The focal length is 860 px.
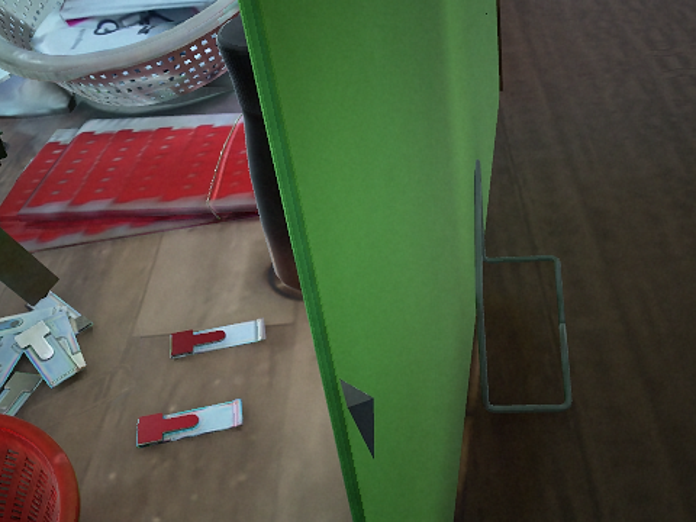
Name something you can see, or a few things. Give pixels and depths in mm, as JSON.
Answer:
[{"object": "red plastic basket", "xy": [31, 442], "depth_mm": 434}, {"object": "wire stand", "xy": [564, 353], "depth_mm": 522}]

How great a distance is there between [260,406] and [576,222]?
272 millimetres

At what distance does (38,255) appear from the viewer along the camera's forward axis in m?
0.696

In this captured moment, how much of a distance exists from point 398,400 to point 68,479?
208mm

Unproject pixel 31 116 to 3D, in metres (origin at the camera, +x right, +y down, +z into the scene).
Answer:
(-0.335, -0.152, 0.906)

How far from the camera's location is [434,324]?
361 mm

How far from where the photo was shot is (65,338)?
59.8cm

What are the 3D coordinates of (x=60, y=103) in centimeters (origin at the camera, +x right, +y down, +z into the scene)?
(-30.3, -16.5, 90.1)

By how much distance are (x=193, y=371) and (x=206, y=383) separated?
0.016 m

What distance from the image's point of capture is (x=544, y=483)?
45.4 cm

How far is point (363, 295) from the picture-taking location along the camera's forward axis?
0.224 m

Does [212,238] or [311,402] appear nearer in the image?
[311,402]

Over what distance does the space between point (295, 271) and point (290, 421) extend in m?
0.119

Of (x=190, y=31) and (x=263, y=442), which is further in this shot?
(x=190, y=31)

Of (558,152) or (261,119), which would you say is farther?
(558,152)

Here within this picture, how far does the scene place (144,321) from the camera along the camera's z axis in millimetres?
610

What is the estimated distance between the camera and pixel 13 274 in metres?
0.576

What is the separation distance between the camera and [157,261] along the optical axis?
666 mm
